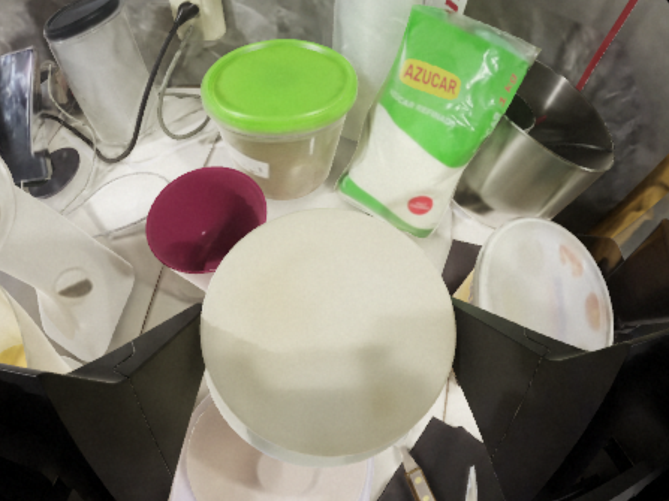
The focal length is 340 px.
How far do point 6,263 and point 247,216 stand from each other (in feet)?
0.656

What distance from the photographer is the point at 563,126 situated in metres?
0.358

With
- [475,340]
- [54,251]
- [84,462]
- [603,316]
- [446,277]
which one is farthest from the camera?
[446,277]

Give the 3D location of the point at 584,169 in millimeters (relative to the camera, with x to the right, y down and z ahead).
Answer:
(231, -76, 246)

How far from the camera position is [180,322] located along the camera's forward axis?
0.085 m

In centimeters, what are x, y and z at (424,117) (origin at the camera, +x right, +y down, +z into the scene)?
(7.7, -11.1, 26.1)

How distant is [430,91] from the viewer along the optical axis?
0.251 meters

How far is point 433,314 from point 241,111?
228 mm

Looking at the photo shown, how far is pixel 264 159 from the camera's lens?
0.284m

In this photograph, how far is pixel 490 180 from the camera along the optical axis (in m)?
0.312

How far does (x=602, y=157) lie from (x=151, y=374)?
1.451ft

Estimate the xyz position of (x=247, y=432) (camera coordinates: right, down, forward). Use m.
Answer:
(-0.028, 0.061, 0.099)

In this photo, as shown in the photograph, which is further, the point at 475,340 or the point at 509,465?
the point at 475,340

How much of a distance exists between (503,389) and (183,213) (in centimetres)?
25.6

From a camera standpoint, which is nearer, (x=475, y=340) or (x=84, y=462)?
(x=84, y=462)

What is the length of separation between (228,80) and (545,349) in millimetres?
307

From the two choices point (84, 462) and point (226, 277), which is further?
point (226, 277)

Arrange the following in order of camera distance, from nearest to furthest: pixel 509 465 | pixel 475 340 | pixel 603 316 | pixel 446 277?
pixel 509 465
pixel 475 340
pixel 603 316
pixel 446 277

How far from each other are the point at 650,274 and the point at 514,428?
0.502 m

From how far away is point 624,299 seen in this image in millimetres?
399

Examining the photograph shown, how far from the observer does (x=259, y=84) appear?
269 millimetres

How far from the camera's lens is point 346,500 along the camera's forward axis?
210 mm

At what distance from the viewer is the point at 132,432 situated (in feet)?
0.171
